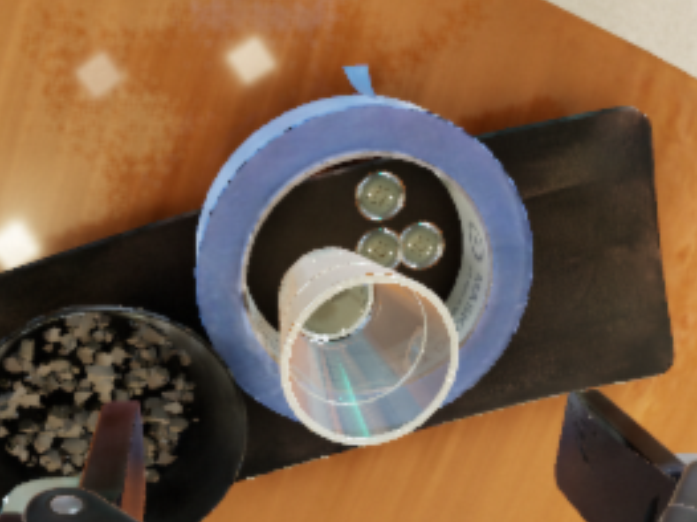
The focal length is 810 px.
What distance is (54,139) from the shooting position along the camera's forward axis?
0.855ft

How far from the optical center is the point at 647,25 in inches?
43.48

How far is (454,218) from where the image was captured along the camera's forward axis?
28.2 cm

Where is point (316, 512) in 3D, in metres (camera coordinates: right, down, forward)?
(-0.011, 0.101, 0.313)

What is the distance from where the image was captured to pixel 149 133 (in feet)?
0.876

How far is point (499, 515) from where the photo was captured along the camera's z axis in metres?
0.330

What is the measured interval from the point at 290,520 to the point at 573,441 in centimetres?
18.4

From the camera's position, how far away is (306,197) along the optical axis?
10.49 inches

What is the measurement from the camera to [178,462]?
0.879 feet

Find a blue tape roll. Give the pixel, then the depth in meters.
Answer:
[268,176], 0.232 meters

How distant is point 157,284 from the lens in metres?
0.266

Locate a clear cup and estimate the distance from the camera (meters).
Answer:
(345,321), 0.279 meters

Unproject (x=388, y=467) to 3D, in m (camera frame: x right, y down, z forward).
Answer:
(0.017, 0.082, 0.314)
